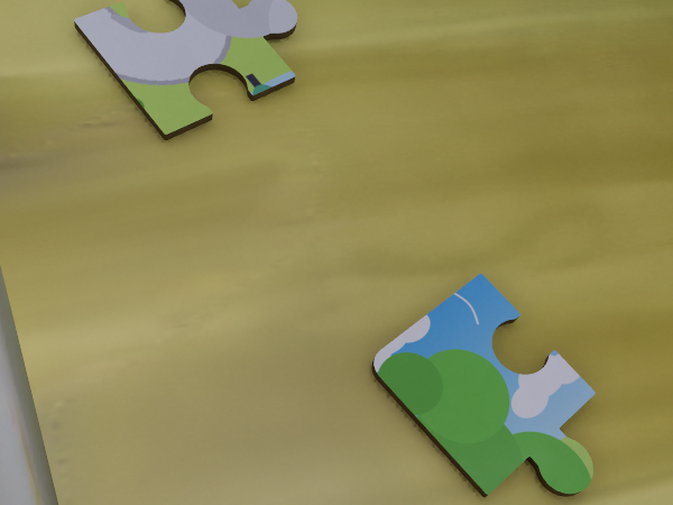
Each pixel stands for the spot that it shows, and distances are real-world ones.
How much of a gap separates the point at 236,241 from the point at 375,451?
6.2 cm

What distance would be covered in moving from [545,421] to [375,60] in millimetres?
116

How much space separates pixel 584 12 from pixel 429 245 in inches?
4.30

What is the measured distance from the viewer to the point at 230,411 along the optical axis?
196mm

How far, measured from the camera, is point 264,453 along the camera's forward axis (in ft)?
0.63

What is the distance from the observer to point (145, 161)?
22.6cm

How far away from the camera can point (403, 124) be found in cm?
24.8

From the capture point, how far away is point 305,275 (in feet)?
0.71

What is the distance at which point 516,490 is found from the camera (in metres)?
0.20

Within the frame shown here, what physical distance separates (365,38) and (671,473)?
147 millimetres

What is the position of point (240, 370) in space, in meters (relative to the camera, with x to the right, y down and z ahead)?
(-0.022, 0.027, 0.202)

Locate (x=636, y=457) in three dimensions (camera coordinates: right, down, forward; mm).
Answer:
(74, 50, 208)

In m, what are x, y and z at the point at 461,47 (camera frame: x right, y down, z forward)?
(0.038, -0.060, 0.267)

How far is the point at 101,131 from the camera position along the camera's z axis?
0.750ft

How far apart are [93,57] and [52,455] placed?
10.7 centimetres

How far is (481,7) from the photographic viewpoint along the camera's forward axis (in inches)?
10.94

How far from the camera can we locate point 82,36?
0.793ft
